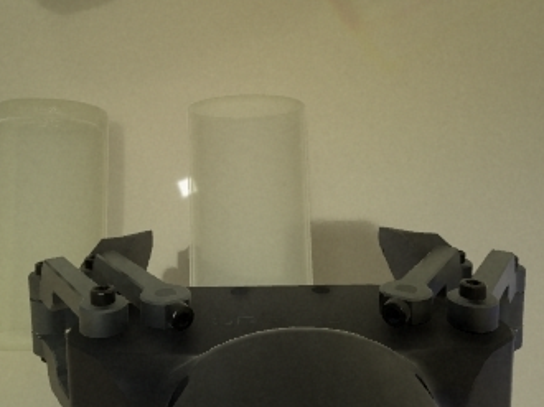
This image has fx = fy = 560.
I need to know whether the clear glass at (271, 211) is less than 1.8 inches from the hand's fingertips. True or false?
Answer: True.
